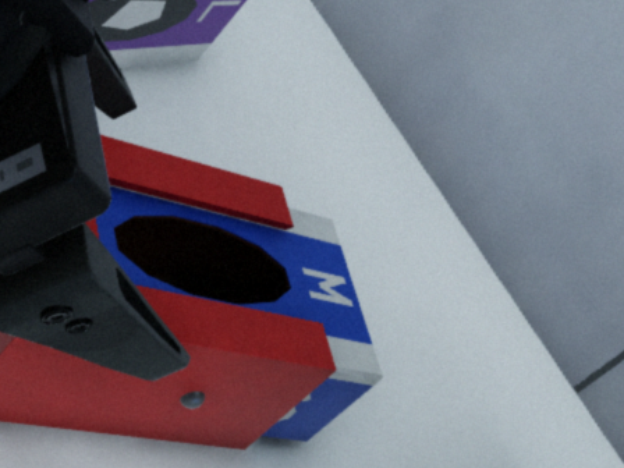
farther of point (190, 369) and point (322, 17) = point (322, 17)
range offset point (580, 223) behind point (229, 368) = 194 mm
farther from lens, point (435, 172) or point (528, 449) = point (435, 172)
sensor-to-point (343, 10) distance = 631 mm
